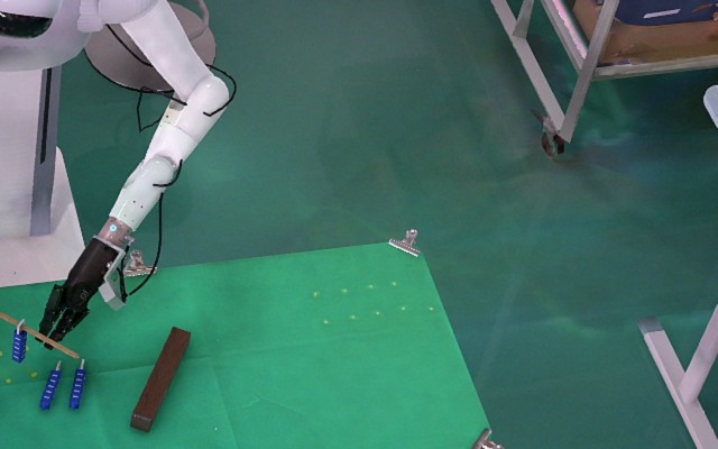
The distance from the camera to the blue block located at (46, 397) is 15.1ft.
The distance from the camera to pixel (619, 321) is 19.4ft.
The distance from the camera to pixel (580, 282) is 19.7ft.
